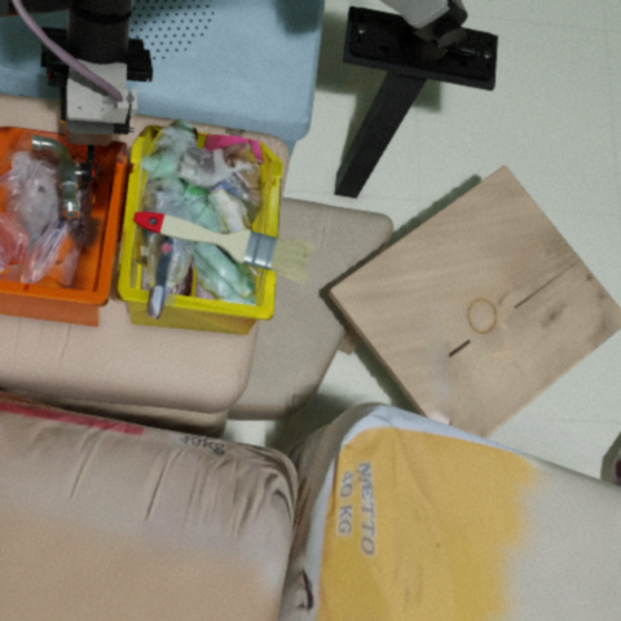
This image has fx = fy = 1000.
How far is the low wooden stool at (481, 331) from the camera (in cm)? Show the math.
Actual size ≈ 30.7 cm
Edge pixels: (405, 236), (535, 398)
Size in pixels = sqrt((535 - 405)^2 + (398 - 236)^2) = 208 px
Distance = focal length * actual size / size in pixels = 1000 * 30.7 / 208 = 147.6 cm
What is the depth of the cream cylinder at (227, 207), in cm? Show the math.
Actual size ≈ 5.0 cm
Edge pixels: (218, 189), (240, 230)
Size in pixels = sqrt((240 - 218)^2 + (230 - 189)^2) = 47 px
Distance = focal length * actual size / size in pixels = 1000 * 5.0 / 47 = 106.4 cm
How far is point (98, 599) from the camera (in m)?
0.86
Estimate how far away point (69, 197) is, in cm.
97.0
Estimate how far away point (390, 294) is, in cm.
147.2
